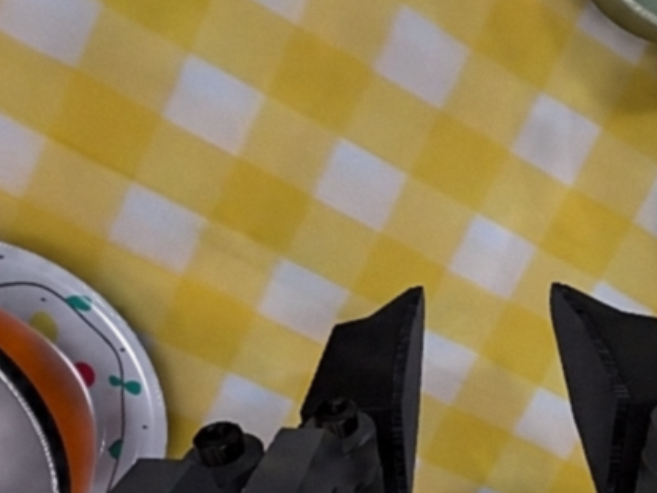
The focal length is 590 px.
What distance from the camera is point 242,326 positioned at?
25.3 centimetres

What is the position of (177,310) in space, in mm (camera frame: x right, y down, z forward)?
(-56, 29, 256)

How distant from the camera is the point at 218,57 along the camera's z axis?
0.248 metres

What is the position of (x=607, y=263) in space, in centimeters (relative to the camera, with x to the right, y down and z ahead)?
(12.0, 0.7, 23.4)

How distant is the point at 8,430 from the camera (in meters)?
0.256

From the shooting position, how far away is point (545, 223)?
0.775 ft

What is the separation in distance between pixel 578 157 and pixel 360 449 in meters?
0.202

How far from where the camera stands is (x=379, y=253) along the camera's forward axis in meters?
0.245

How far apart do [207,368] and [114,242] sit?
0.059 m

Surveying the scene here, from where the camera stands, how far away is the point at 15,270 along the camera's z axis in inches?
9.78

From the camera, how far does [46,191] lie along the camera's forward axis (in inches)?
10.12

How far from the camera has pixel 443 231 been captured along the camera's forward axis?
242 millimetres

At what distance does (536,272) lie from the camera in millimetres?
238

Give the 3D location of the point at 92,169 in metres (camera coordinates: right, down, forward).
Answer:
(-0.082, -0.024, 0.255)
